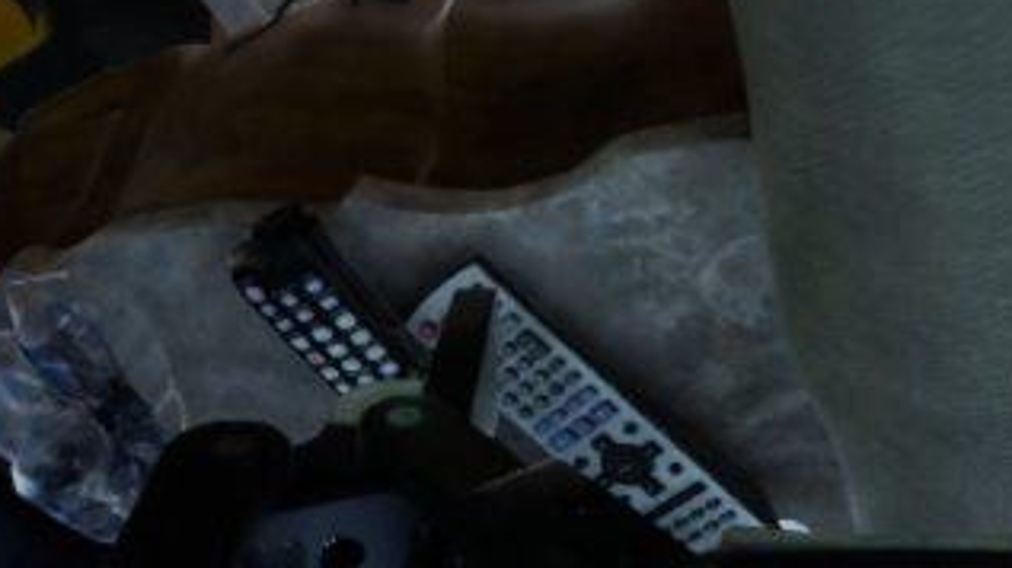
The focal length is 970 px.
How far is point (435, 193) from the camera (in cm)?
40.7
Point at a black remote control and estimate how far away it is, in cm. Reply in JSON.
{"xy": [317, 327], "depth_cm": 40.5}
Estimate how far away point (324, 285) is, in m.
0.393
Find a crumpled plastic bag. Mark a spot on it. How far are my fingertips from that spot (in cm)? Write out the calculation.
Where the fingertips would meet: at (750, 316), depth ≈ 17.2 cm
Crumpled plastic bag: at (81, 330), depth ≈ 41.1 cm
Forward = object depth - fingertip depth = 41.1 - 17.2 = 23.9 cm
Right of the fingertips ≈ -23.9 cm
Down from the fingertips ≈ 2.6 cm
Distance = sqrt(forward^2 + right^2 + down^2) = sqrt(23.9^2 + (-23.9)^2 + 2.6^2) = 33.9 cm
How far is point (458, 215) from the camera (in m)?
0.395
